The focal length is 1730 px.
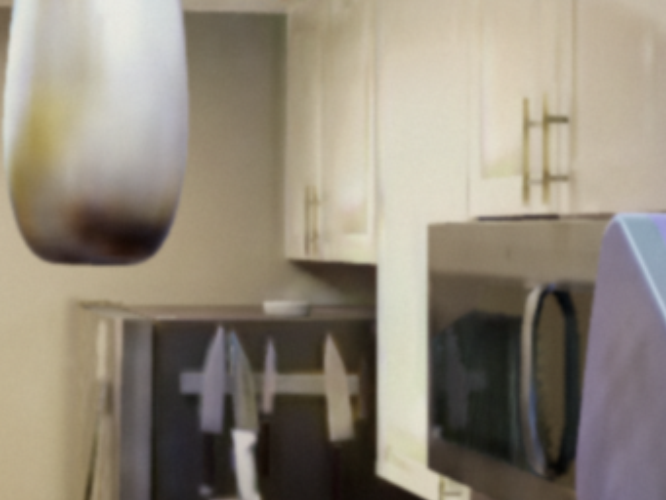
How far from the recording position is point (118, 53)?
144 mm

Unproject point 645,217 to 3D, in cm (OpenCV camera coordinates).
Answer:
(1.7, -0.2, 9.9)

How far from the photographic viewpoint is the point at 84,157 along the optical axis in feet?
0.47

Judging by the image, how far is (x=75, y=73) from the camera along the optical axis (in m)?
0.14

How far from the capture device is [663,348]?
90 millimetres

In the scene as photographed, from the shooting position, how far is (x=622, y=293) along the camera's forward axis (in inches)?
3.85

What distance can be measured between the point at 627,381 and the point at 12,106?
6.9cm

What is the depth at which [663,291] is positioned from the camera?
92 millimetres

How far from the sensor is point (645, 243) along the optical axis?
0.10m

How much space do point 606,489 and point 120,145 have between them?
0.190ft

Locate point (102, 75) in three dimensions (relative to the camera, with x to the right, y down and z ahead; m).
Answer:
(-0.019, -0.015, 0.143)

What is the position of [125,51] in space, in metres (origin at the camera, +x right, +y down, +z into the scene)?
(-0.017, -0.017, 0.144)

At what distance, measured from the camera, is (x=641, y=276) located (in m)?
0.09

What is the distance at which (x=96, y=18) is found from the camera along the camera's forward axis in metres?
0.14
